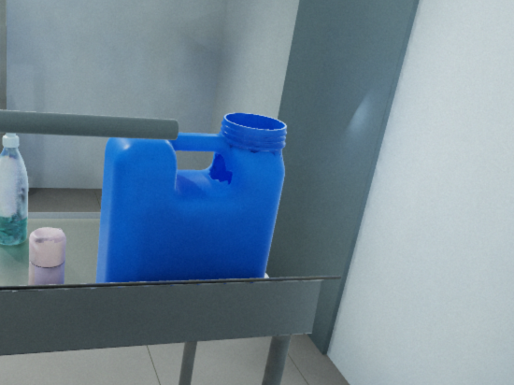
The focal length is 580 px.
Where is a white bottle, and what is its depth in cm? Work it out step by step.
Pixel: (11, 210)
Opposite edges: (10, 147), (10, 244)
Size in pixels = 244 - 147 = 97 px
Real size ≈ 22.6 cm
Depth = focal length * real size / size in pixels = 580 * 22.6 / 97 = 135.1 cm
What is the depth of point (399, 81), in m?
2.162
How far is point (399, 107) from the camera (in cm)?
216.1
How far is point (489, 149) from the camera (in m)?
1.757
